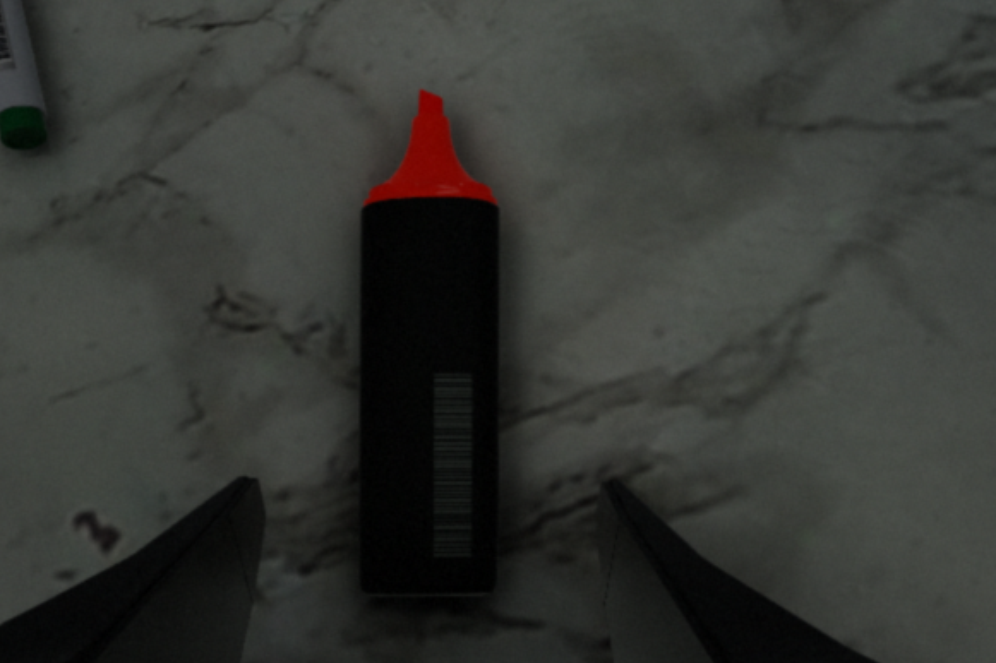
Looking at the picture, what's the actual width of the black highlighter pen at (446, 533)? ~25 millimeters
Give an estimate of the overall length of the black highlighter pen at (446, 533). ~94 millimeters
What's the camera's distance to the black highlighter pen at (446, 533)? ~151 millimeters
